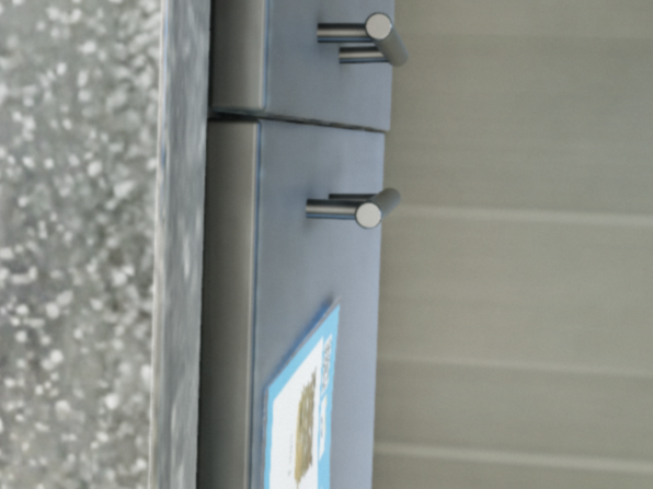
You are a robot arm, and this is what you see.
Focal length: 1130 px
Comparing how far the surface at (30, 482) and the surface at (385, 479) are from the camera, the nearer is the surface at (30, 482).
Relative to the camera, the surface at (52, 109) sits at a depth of 20.5 cm.
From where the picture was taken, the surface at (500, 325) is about 106.0 cm away.
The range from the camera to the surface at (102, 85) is 20.4 cm.
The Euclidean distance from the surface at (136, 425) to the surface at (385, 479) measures 90.4 cm.
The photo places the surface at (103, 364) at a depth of 20.9 cm.
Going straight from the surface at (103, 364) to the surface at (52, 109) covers 4.8 cm.
